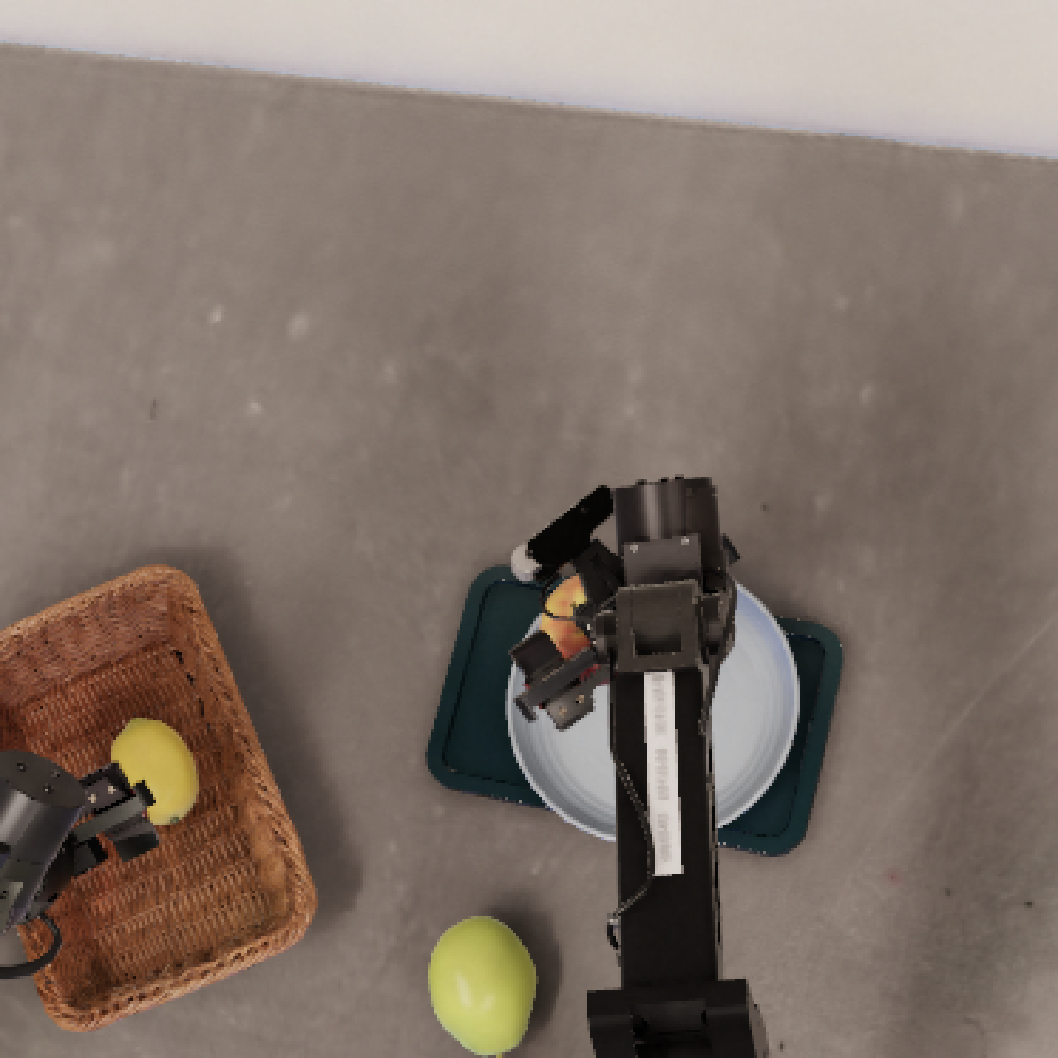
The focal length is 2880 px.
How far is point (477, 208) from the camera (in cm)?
212.7
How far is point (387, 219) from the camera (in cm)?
213.9
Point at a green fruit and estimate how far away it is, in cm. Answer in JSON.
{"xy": [483, 999], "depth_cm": 186.5}
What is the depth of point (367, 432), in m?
2.09
